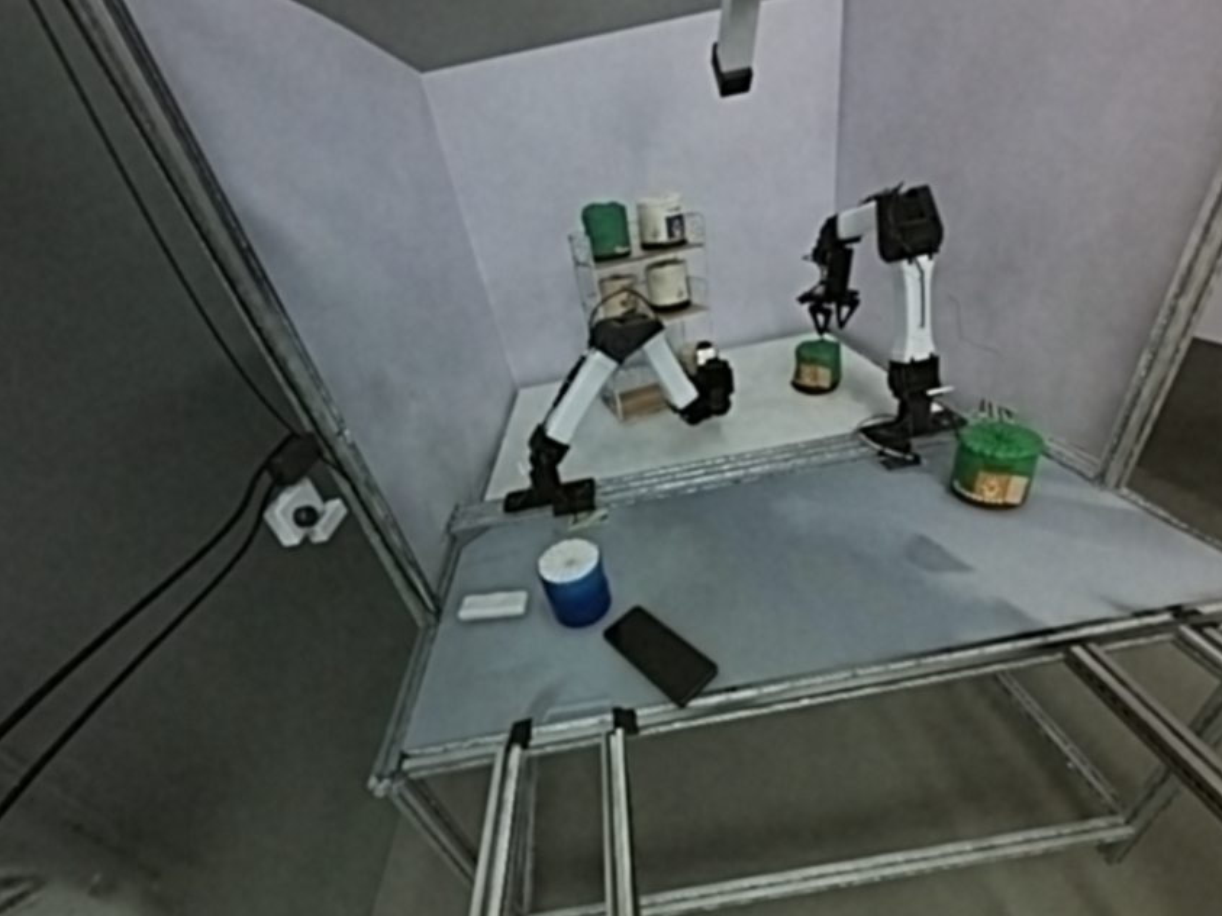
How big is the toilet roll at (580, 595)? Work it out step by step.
Actual size ≈ 13.7 cm
Opposite edges: (562, 542), (590, 625)
Size in the image = √((590 − 562)² + (625 − 542)²) = 88 px
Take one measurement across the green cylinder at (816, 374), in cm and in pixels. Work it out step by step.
Actual size ≈ 14.8 cm
Opposite edges: (816, 339), (816, 395)
Size in the image = 395 − 339 = 56 px
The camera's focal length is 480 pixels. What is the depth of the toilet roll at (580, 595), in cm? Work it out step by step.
Depth = focal length × actual size / size in the image = 480 × 13.7 / 88 = 74.7 cm
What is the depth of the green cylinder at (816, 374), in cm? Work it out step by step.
Depth = focal length × actual size / size in the image = 480 × 14.8 / 56 = 126.9 cm
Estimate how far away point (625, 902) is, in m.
0.465
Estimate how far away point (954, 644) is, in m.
0.631
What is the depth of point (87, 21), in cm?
41.1
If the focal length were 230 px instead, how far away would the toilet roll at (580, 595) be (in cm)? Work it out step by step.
Depth = focal length × actual size / size in the image = 230 × 13.7 / 88 = 35.8 cm
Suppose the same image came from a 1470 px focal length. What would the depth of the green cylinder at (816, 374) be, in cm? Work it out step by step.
Depth = focal length × actual size / size in the image = 1470 × 14.8 / 56 = 388.5 cm
